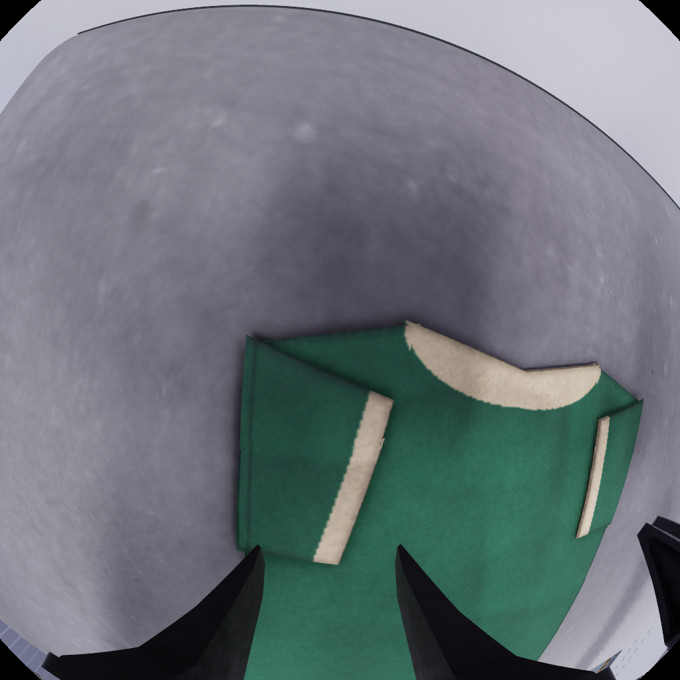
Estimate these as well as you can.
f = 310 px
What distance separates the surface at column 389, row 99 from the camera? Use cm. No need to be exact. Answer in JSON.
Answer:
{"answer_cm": 18}
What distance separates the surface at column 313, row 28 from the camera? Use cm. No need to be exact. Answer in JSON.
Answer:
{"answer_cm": 19}
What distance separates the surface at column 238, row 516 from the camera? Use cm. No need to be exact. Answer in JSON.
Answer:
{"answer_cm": 15}
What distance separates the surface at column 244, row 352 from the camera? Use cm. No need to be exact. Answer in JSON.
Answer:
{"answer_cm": 16}
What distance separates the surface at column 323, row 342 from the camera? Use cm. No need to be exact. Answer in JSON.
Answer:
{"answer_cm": 16}
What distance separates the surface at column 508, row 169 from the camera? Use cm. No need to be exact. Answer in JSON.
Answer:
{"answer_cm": 19}
